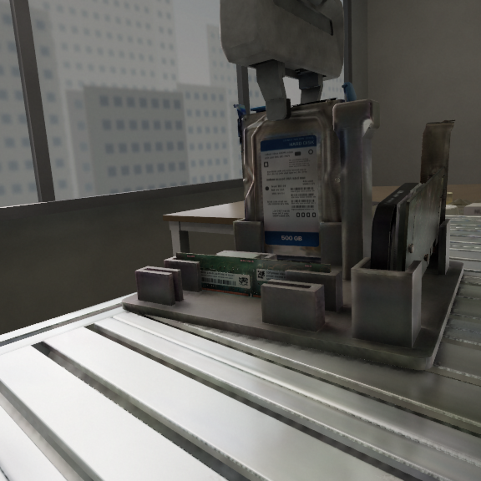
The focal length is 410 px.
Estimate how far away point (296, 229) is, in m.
0.408
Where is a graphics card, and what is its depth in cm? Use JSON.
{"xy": [425, 210], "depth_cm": 26.6}
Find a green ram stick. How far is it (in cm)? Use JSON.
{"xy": [235, 276], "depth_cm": 32.2}
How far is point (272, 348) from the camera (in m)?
0.244
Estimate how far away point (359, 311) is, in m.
0.226
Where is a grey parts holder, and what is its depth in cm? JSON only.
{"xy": [373, 318], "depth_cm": 22.2}
